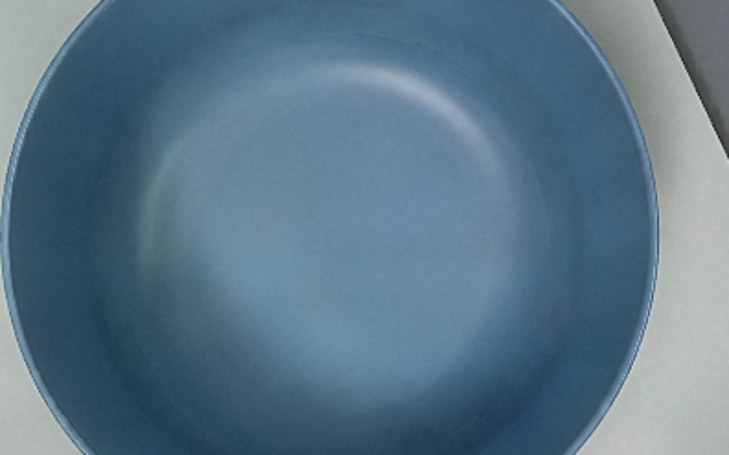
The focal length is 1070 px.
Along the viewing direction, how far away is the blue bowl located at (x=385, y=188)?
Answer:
Approximately 23.7cm
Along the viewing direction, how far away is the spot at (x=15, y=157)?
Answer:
Approximately 18.2cm
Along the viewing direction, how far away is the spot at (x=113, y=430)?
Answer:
Approximately 19.3cm
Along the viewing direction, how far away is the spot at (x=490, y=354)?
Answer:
Approximately 23.2cm
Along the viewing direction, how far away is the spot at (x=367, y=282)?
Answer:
Approximately 23.5cm
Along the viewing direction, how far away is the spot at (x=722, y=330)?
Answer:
Approximately 23.9cm
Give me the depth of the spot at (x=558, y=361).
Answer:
Approximately 21.7cm
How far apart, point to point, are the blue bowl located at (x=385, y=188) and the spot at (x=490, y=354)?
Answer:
Approximately 4.3cm
